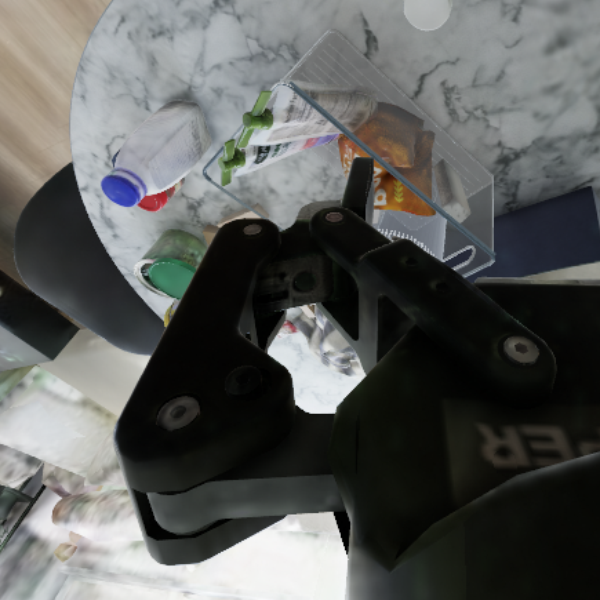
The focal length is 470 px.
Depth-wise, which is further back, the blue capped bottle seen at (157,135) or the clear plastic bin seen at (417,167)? The blue capped bottle.
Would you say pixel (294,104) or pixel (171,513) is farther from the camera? Pixel (294,104).
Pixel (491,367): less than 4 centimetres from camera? No.
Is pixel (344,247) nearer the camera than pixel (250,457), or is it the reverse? Pixel (250,457).
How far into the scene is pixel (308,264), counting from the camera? 11.5 centimetres.
